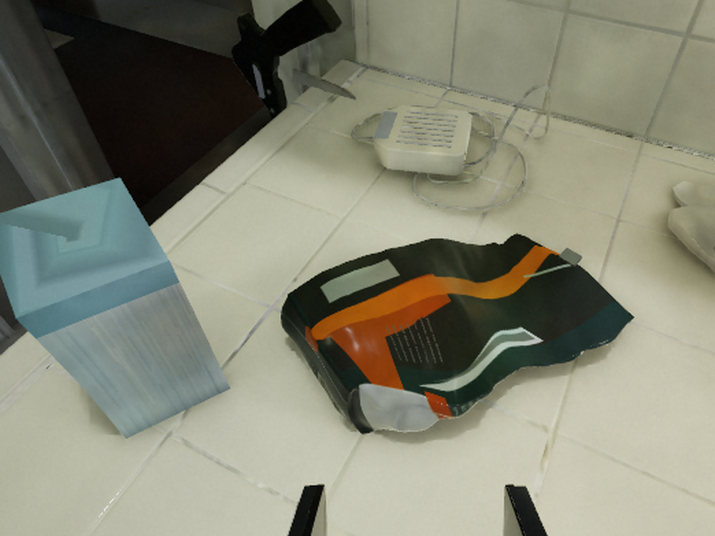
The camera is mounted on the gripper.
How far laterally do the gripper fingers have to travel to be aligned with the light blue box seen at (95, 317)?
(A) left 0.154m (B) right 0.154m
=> (A) left 0.154m
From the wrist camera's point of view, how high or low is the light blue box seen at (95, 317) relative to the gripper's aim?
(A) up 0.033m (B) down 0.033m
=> (A) up 0.033m
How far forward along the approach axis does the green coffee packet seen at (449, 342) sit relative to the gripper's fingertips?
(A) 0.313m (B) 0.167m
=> (B) 0.167m
